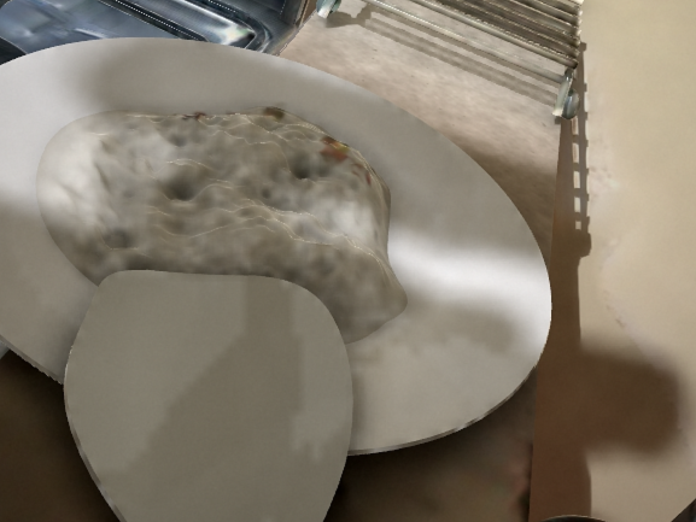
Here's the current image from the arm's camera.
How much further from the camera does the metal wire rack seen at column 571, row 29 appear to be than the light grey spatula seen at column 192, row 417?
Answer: 29.0 centimetres.
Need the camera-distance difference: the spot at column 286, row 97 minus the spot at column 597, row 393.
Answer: -43.0 centimetres.
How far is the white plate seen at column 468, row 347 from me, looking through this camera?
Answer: 26.4 centimetres.
